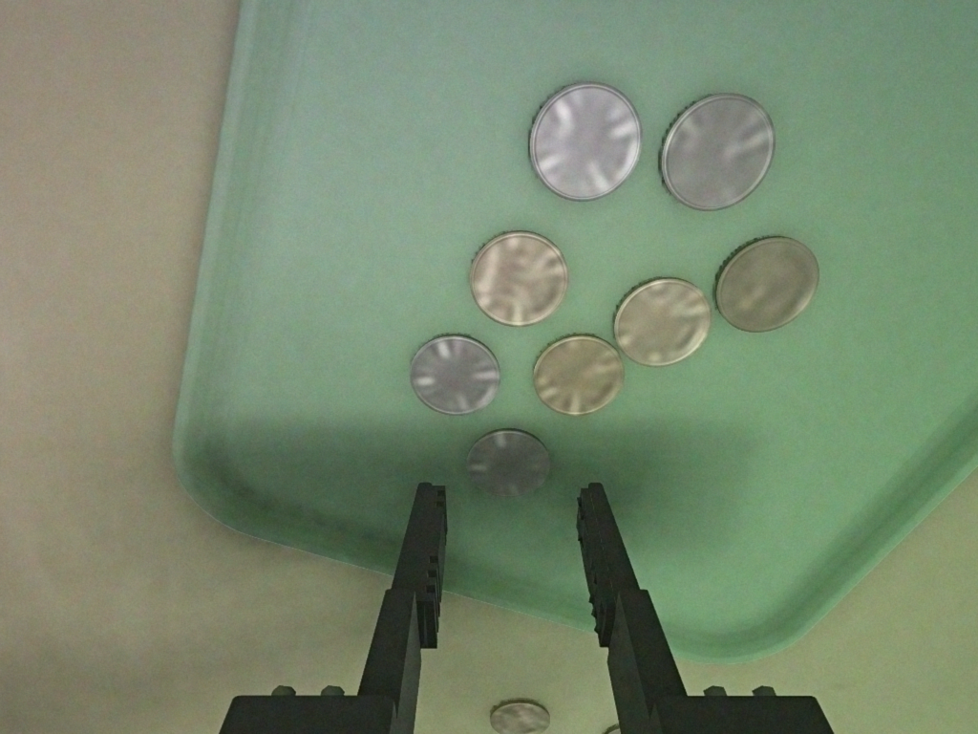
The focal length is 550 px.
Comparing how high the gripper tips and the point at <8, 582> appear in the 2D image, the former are higher.
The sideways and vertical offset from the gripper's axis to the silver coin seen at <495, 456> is 4 mm left and 9 mm up.
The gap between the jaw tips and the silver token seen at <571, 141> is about 94 mm.
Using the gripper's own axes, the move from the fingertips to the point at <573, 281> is 15 mm right, 60 mm up and 14 mm forward.
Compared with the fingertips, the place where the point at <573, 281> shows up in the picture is higher.
